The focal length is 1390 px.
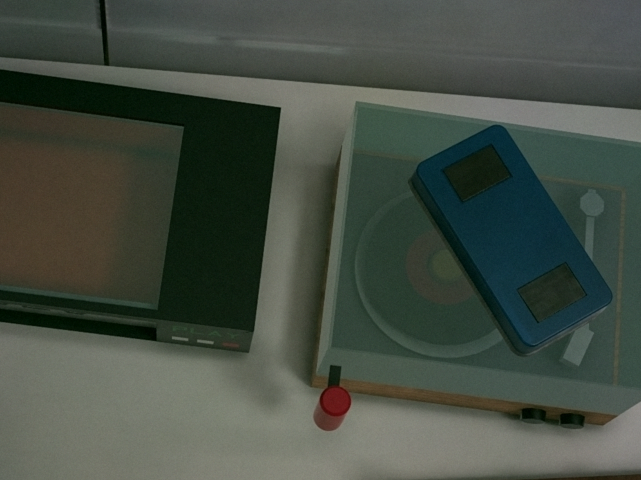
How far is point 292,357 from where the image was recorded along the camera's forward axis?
785 millimetres

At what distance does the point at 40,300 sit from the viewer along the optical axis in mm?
729

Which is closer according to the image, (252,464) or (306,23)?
(252,464)

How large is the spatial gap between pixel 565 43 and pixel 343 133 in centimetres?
14.2

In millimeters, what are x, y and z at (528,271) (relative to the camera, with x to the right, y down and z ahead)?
(103, 16, 689)

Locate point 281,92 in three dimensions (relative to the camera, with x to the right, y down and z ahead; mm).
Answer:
(-23, -88, 835)

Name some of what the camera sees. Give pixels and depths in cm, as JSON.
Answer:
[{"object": "black box", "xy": [97, 169], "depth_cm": 75.8}, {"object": "blue whiteboard eraser", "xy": [489, 248], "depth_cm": 69.1}]

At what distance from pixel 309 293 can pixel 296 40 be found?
0.508ft

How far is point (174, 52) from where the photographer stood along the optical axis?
0.855 m

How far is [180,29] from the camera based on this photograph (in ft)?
2.709

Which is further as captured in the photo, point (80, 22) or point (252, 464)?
point (80, 22)

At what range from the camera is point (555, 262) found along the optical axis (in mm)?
692

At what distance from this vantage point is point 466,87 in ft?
2.930

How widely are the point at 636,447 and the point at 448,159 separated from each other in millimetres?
214

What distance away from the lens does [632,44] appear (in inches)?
32.64

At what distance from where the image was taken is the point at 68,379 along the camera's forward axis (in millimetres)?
769

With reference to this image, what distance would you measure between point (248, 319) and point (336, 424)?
0.073 m

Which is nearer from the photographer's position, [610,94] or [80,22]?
[80,22]
